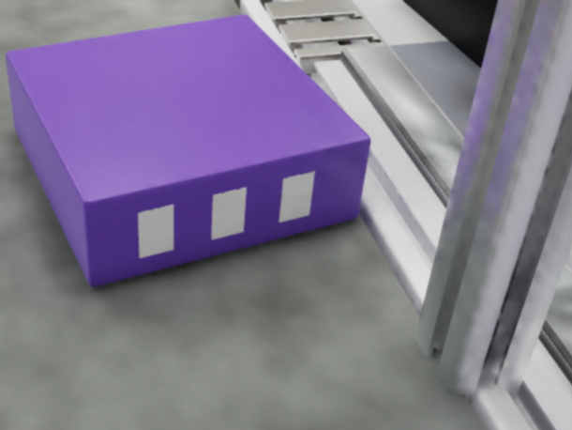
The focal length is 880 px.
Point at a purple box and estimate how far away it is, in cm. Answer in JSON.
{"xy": [112, 132], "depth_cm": 34.7}
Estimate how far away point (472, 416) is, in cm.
30.1
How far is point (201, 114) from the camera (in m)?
0.361
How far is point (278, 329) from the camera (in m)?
0.328
